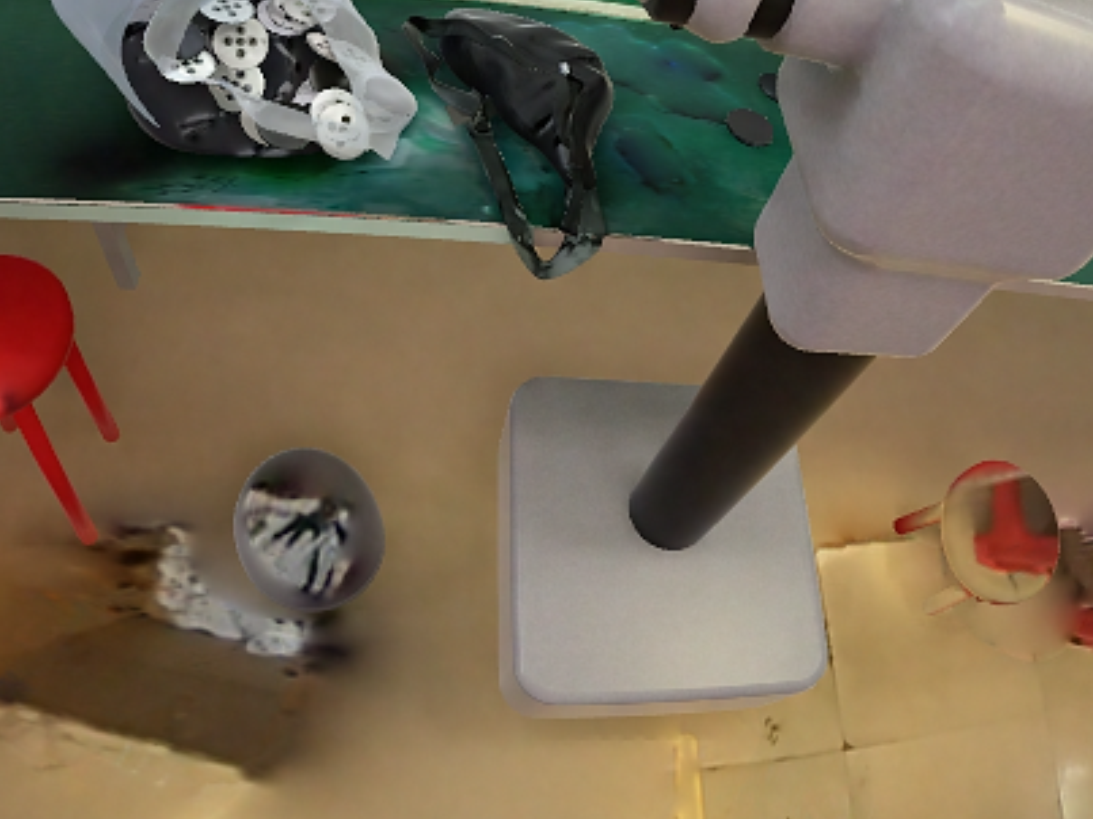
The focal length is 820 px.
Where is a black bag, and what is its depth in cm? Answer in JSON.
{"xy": [535, 66], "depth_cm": 88.3}
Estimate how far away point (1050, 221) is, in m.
0.498
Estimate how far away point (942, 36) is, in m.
0.397
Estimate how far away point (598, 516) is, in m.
1.180
